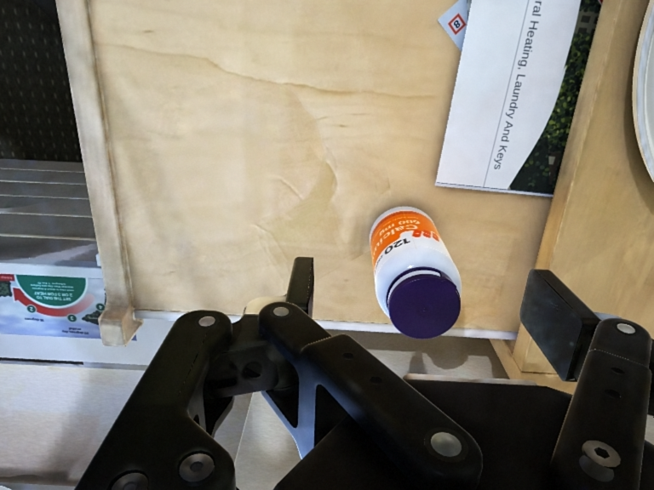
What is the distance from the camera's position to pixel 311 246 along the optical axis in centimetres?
34.0

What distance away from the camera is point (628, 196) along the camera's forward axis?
279 mm

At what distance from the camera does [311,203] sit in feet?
1.070

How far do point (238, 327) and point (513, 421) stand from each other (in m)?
0.069

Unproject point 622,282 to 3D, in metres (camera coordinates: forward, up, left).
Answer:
(0.302, -0.025, -0.203)

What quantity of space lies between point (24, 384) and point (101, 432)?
5.03 inches

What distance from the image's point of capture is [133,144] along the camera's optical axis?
1.027ft

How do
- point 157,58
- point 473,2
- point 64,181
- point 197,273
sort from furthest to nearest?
point 64,181, point 197,273, point 157,58, point 473,2

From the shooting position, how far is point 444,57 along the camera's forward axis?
0.932 ft

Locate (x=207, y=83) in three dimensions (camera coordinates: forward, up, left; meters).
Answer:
(0.295, 0.108, 0.080)

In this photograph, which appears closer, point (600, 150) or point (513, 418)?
point (513, 418)

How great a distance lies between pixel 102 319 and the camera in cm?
34.9

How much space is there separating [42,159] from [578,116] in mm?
1115

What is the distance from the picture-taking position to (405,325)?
242mm

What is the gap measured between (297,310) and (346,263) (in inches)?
9.01

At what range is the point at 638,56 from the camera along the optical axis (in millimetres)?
234

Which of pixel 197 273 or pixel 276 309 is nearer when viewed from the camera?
pixel 276 309
